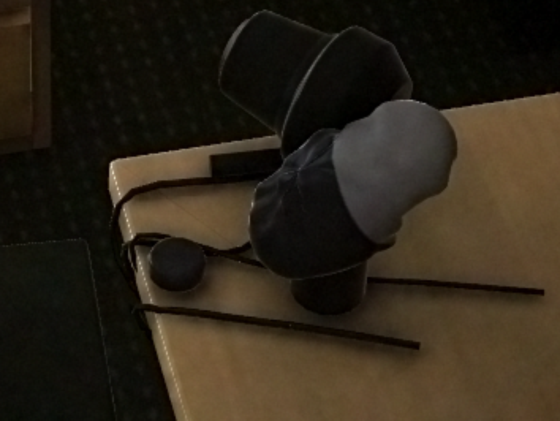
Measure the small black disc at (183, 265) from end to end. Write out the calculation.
Physical span ≈ 3.3 cm
Opposite edges: (149, 265), (205, 265)
Apparent span = 205 - 149 = 56 px
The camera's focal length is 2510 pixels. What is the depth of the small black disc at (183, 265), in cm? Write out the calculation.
Depth = focal length × physical span / apparent span = 2510 × 3.3 / 56 = 147.9 cm
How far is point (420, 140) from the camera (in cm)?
134.5
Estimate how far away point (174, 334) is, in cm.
142.4
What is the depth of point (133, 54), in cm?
270.4
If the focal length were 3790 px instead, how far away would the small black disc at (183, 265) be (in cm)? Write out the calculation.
Depth = focal length × physical span / apparent span = 3790 × 3.3 / 56 = 223.3 cm
